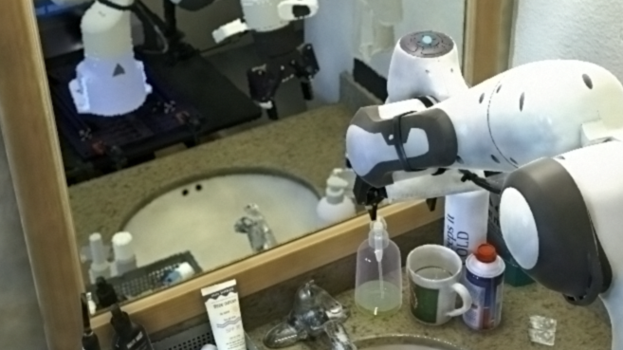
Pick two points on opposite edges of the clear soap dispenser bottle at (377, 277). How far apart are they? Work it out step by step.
Real span ≈ 7.8 cm
Endpoints: (355, 277), (401, 277)
Span in the image = 401 − 355 = 46 px
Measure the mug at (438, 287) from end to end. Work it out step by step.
Real span ≈ 13.1 cm
Endpoints: (434, 244), (442, 323)
Span in the image = √((442 − 434)² + (323 − 244)²) = 79 px
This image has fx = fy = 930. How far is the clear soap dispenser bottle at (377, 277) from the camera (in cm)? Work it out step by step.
Distance from the camera = focal length × real span / span in the image = 930 × 7.8 / 46 = 157.7 cm
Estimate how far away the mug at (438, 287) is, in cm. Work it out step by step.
Distance from the camera = focal length × real span / span in the image = 930 × 13.1 / 79 = 154.2 cm
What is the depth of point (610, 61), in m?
1.43
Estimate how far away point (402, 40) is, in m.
1.19
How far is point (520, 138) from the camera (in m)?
0.85
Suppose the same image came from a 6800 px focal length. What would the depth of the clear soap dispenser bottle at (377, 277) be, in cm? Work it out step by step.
Distance from the camera = focal length × real span / span in the image = 6800 × 7.8 / 46 = 1153.0 cm
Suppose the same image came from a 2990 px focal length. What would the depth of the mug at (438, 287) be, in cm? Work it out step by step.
Distance from the camera = focal length × real span / span in the image = 2990 × 13.1 / 79 = 495.8 cm
